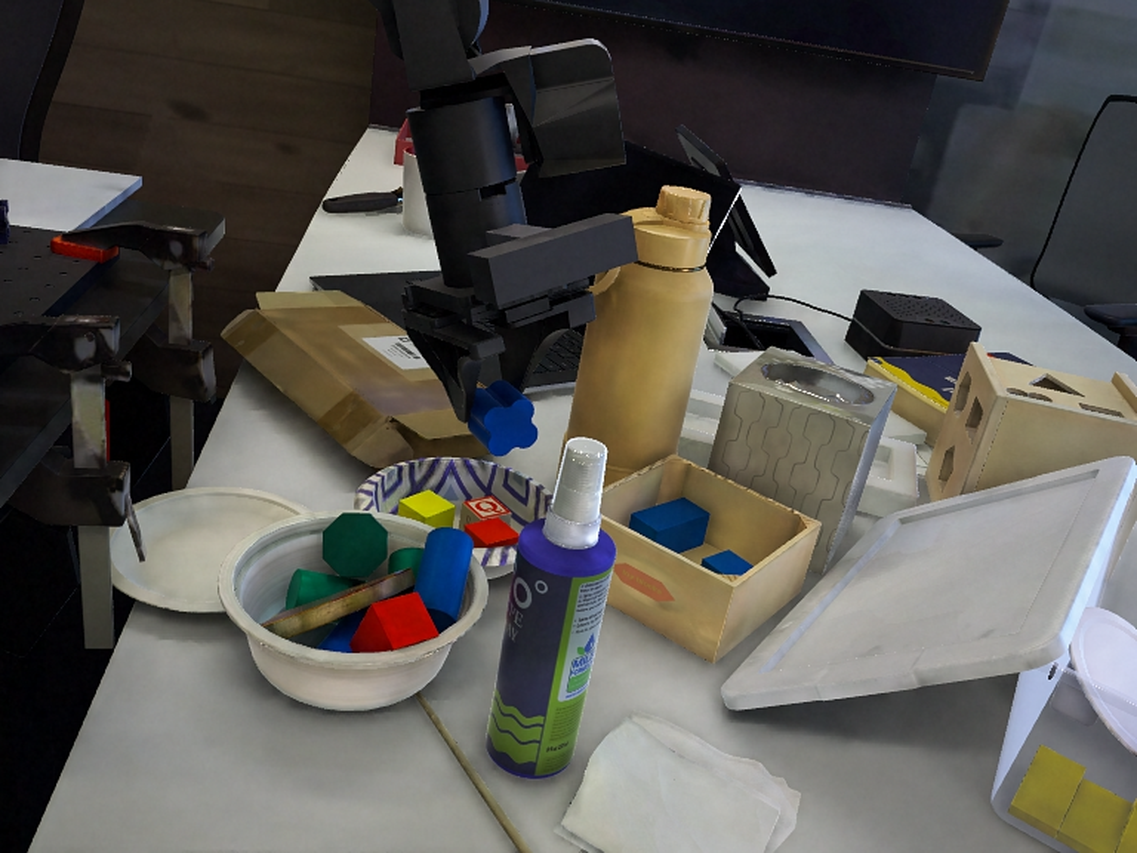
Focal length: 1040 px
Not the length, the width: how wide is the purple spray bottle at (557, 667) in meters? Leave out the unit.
0.048
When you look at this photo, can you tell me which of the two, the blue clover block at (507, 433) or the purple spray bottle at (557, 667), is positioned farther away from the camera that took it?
blue clover block
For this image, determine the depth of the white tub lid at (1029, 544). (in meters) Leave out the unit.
0.685
